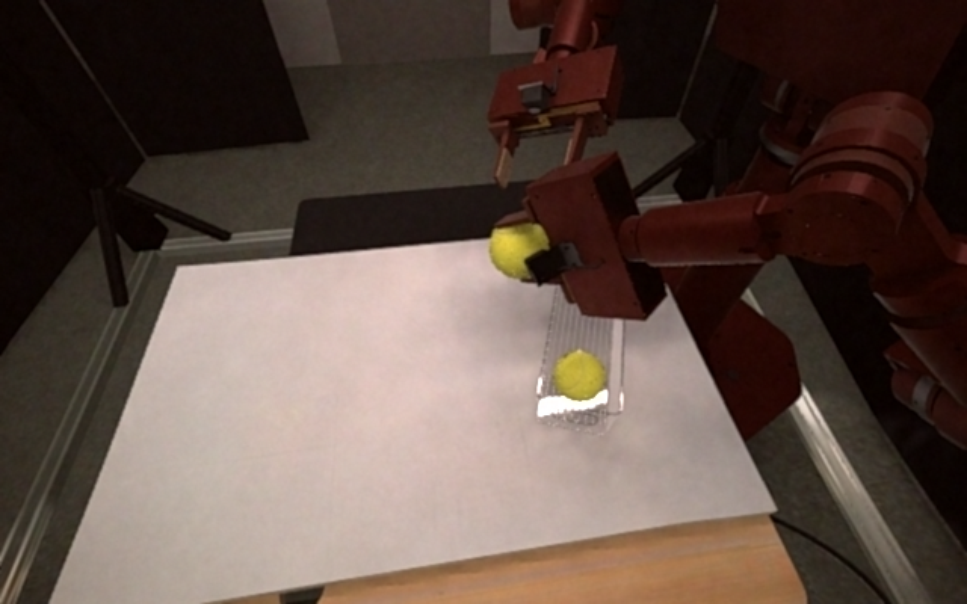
- required jaw opening for the yellow tennis ball at (574, 381): 6.5 centimeters
